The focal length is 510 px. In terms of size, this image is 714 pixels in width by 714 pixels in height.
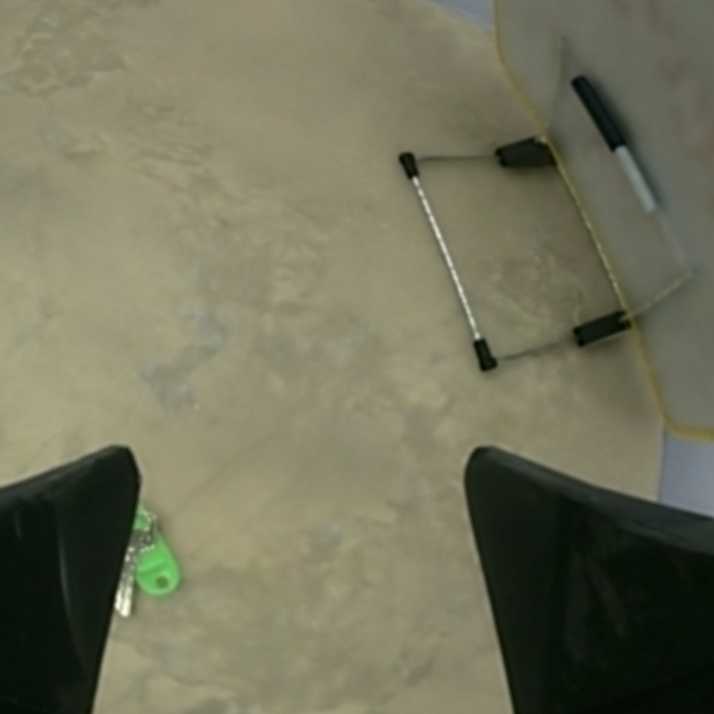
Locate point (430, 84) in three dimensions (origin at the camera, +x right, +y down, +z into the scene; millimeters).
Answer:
(64, -224, 378)

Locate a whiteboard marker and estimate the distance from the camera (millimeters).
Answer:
(644, 195), 232 millimeters

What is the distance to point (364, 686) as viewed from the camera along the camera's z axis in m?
0.23

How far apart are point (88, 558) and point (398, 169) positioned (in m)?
0.32

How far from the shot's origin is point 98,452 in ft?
0.30

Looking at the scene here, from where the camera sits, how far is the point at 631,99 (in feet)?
0.69

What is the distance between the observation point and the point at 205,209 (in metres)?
0.28

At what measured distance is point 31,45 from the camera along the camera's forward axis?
0.27 m

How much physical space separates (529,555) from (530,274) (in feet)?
0.99

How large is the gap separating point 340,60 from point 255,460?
305mm

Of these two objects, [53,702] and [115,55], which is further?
[115,55]

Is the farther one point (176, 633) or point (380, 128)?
point (380, 128)

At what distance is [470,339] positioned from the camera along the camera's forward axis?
12.37 inches

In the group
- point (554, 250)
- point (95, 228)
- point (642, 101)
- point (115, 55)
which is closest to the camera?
point (642, 101)

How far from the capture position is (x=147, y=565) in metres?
0.21

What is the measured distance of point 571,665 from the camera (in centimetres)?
6.1

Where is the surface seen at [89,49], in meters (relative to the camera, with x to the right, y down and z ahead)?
(-0.186, -0.220, 0.281)

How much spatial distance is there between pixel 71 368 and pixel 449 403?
20.9 cm
